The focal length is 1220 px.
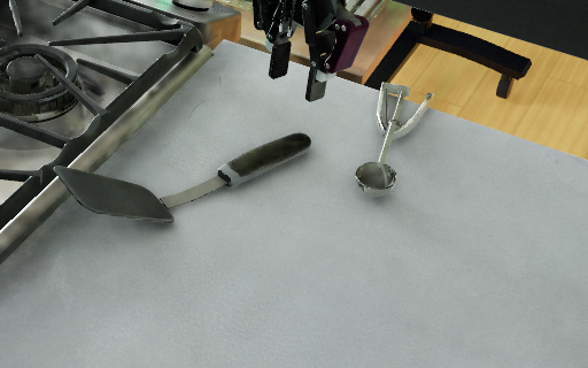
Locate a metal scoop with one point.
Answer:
(376,182)

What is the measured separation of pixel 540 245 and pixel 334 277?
21.5 cm

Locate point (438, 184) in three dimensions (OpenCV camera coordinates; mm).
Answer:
(150, 1, 1273)

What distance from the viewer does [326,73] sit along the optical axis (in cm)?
118.3

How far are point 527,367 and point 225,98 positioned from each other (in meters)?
0.477

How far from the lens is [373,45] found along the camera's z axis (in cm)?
179.7

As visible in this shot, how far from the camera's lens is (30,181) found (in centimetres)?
116.6

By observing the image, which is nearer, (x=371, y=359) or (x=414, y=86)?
(x=371, y=359)

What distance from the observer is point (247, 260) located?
1.165m

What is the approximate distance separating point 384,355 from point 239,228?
8.21 inches

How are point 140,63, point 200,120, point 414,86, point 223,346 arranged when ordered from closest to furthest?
point 223,346
point 200,120
point 140,63
point 414,86

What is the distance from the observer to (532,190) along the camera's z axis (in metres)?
1.276

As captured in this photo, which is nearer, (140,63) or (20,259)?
(20,259)

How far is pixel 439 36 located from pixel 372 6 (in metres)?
1.150

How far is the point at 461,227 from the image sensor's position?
122.4 centimetres

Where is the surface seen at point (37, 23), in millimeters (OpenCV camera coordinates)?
(-311, -194, 1482)

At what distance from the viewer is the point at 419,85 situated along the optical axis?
2999mm

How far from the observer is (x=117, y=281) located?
3.714 ft

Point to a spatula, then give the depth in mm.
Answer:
[137,204], 1181 mm
